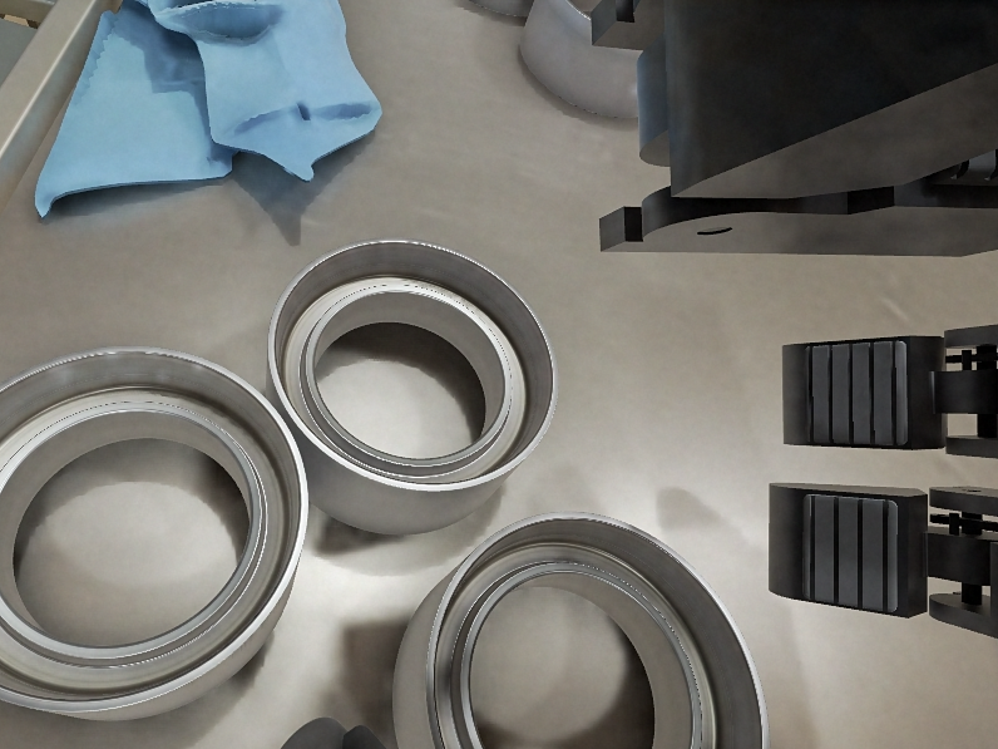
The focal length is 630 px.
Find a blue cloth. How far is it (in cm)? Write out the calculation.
Location: (128, 116)
Edge pixels: (65, 112), (357, 71)
Apparent size = √((357 − 65)² + (112 − 71)²) = 295 px
True size ≈ 9.7 cm
Depth = focal length × true size / apparent size = 630 × 9.7 / 295 = 20.7 cm
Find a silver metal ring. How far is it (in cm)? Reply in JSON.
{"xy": [633, 584], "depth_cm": 14.6}
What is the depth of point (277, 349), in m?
0.146
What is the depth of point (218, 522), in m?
0.152
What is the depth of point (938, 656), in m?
0.177
